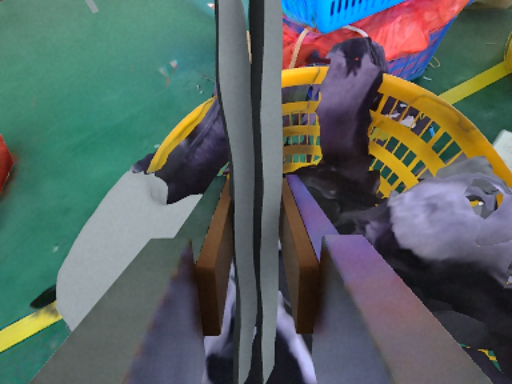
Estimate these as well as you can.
Query: to reach the yellow basket at [430, 108] the gripper should move how much each direction in its frame
I need it in mm.
Result: right: 259 / up: 17 / forward: 311
